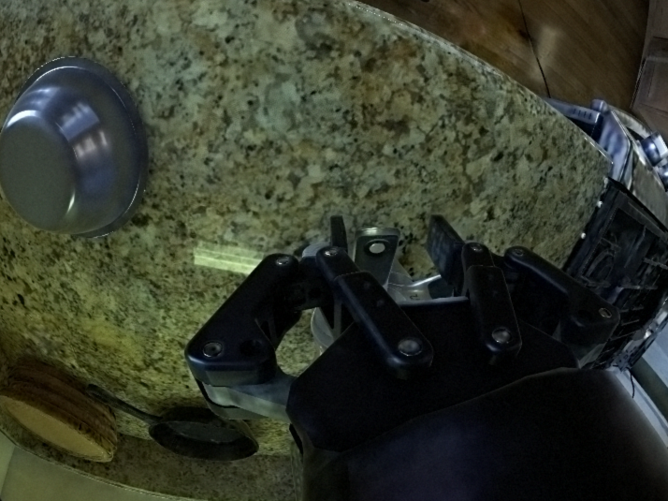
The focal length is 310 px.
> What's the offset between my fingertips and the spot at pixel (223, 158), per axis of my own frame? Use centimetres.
10.1cm left / 3.1cm up / 4.3cm forward
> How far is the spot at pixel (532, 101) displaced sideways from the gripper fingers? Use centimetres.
14.3cm right
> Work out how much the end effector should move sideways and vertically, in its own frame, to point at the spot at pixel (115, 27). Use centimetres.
16.8cm left / 12.8cm up
